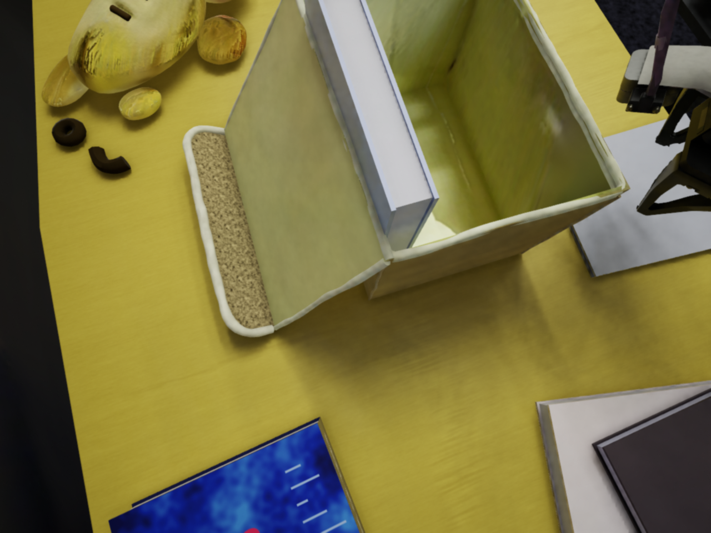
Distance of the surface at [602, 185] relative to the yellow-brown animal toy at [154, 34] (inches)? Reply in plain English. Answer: ~19.4 inches
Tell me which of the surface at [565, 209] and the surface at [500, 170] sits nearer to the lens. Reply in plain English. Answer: That would be the surface at [565, 209].
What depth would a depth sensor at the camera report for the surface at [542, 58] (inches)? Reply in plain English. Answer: Maybe 11.9 inches.
